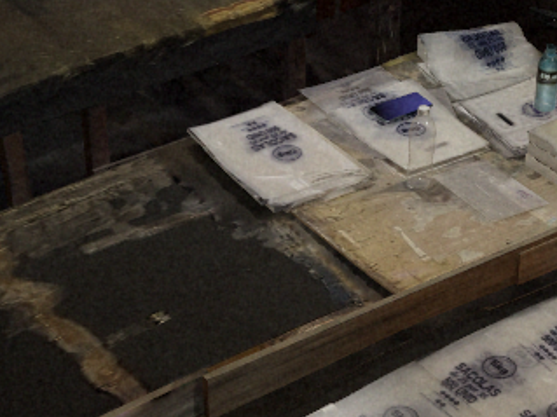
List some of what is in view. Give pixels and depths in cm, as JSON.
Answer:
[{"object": "flat clear plastic packet", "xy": [503, 196], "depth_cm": 408.7}]

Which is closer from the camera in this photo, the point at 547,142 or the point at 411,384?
the point at 411,384

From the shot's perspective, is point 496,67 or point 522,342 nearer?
point 522,342

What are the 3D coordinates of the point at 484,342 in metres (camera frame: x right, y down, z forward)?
(0.432, 0.282, 3.636)

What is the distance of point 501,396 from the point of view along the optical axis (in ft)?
11.454

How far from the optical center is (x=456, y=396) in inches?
137.83

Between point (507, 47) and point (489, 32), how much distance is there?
0.226ft

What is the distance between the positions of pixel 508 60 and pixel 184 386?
162.5 cm

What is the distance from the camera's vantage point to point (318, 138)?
424.5cm

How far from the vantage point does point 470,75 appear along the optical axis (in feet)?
14.963

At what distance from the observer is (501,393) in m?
3.500

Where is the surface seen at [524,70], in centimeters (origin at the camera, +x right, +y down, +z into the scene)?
(65.1, -36.5, 458.5)

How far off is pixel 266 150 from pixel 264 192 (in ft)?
0.619

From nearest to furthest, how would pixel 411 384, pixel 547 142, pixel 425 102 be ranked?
pixel 411 384 < pixel 547 142 < pixel 425 102

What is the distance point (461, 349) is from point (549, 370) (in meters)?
0.186

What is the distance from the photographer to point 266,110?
4.349m

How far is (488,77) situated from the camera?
4554 millimetres

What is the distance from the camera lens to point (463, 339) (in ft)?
11.960
